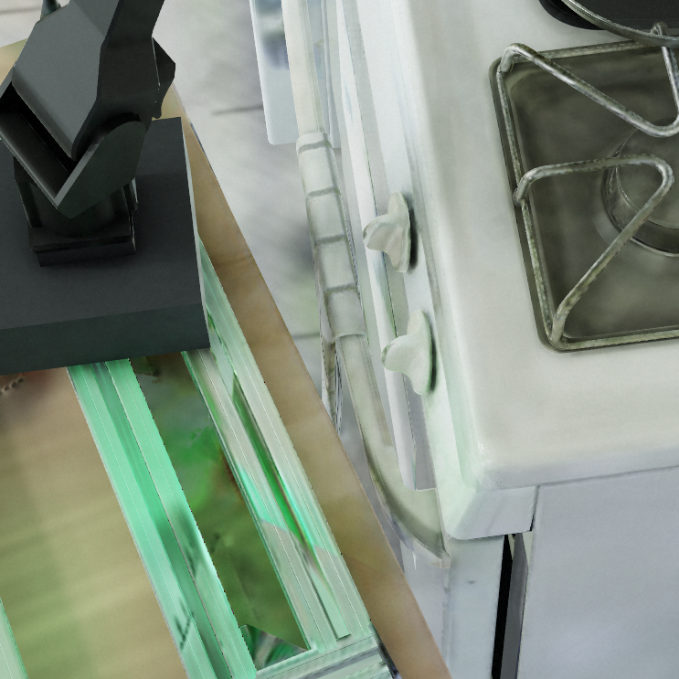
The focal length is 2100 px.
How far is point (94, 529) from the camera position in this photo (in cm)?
136.6

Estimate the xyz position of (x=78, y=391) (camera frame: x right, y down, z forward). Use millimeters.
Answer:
(-170, 34, 1368)

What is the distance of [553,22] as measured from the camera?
140.3 cm

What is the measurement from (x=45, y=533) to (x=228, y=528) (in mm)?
119

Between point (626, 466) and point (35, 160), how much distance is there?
1.308ft

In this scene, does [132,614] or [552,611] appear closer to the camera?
[132,614]

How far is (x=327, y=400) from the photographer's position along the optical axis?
1.525m

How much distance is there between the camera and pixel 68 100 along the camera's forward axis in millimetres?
1209

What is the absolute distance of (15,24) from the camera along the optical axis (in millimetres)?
2524

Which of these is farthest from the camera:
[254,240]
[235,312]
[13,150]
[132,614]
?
[254,240]

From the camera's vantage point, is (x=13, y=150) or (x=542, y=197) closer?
(x=13, y=150)

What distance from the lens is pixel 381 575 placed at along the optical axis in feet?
4.412

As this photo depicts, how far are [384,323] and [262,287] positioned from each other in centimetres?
32.7

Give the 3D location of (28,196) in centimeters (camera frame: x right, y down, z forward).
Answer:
(-18.9, -8.7, 128.2)

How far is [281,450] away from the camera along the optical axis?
1.343 m

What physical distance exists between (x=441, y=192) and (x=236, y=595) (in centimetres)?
28.8

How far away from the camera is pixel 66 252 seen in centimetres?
132.3
